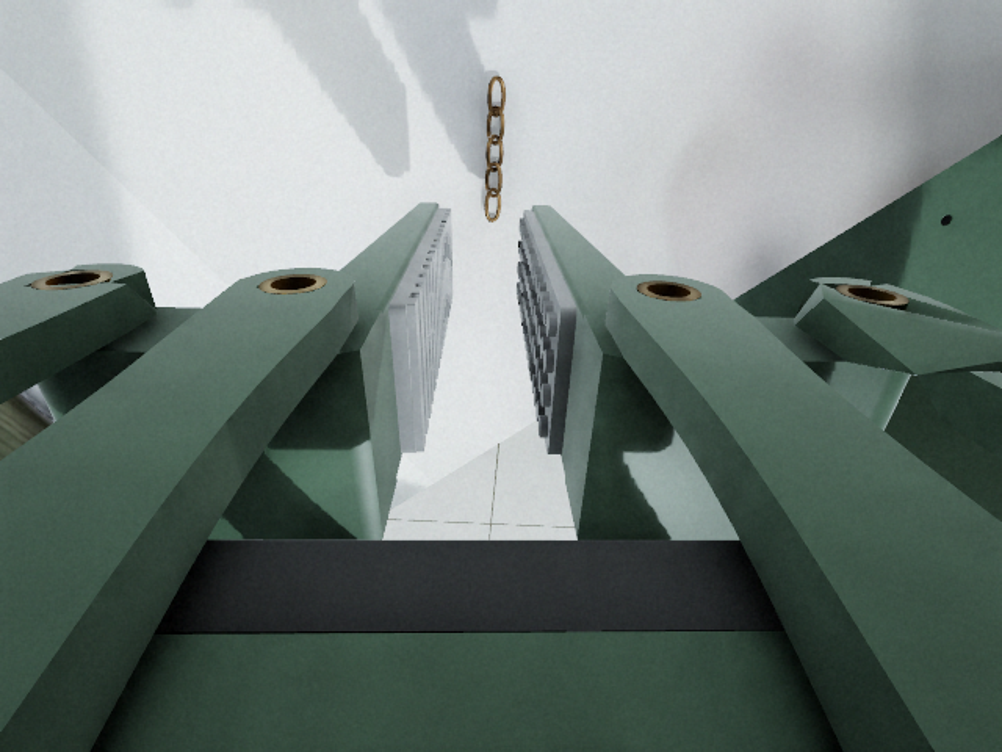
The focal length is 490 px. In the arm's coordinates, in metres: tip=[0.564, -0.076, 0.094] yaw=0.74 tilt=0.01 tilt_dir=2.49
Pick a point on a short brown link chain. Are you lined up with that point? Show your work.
Short brown link chain: pixel (500, 112)
Going straight down, the gripper lands at: (485, 221)
Gap right in the picture ≈ 0.004 m
Gap up in the picture ≈ 0.031 m
Picture right, in the arm's axes = (cos(yaw), sin(yaw)) = (cos(0.74), sin(0.74)) = (0.738, 0.674)
Picture up, in the arm's axes = (-sin(yaw), cos(yaw)) = (-0.674, 0.738)
Move = gap right × picture right + gap up × picture up = 0.004 × (0.738, 0.674) + 0.031 × (-0.674, 0.738) = (-0.018, 0.026) m
Goal = tip + move = (0.564, -0.076) + (-0.018, 0.026) = (0.546, -0.050) m
Distance to move = √((-0.018)² + 0.026²) = 0.032 m
Lined up (within 0.02 m)? 0.032 ≥ 0.02, so no
